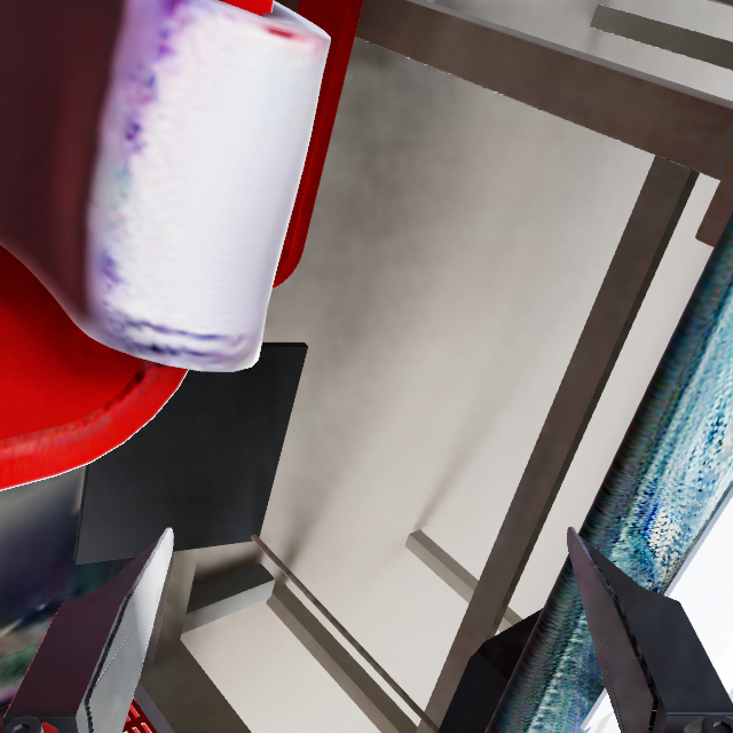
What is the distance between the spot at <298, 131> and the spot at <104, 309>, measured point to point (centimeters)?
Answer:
That's roughly 9.2 centimeters.
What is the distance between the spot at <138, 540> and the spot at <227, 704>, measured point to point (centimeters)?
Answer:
That's roughly 30.7 centimeters.
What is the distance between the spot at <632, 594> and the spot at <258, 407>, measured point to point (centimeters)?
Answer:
That's roughly 87.0 centimeters.
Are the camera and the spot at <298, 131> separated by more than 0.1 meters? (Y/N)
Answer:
Y
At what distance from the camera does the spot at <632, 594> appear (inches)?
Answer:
Depth: 6.0 inches.
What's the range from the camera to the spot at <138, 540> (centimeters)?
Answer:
102.1 centimeters, roughly.
